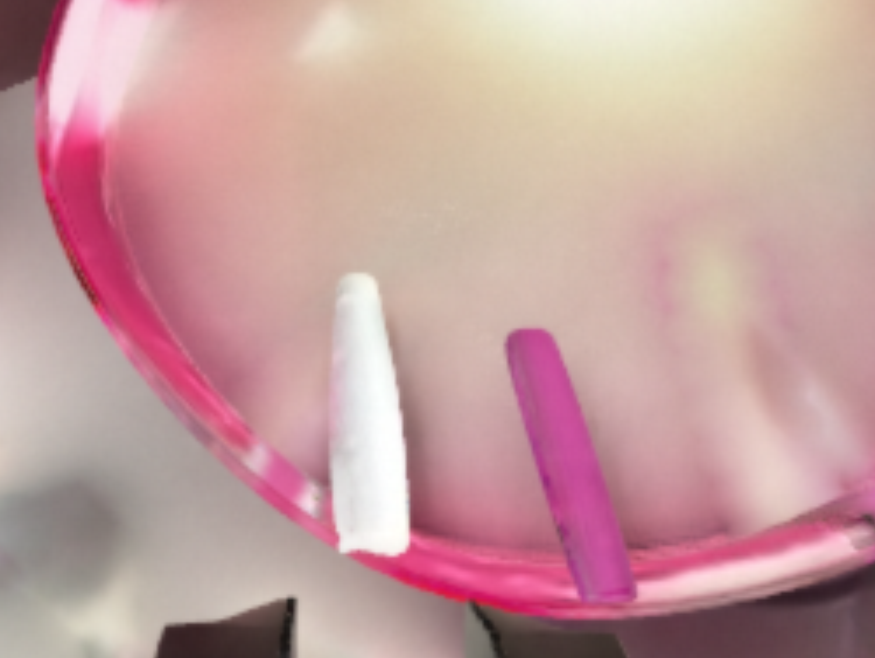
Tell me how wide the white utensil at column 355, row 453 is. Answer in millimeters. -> ~12mm
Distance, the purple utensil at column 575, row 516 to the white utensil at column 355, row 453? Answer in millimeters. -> ~38mm
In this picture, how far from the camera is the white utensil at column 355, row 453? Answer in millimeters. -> ~331mm
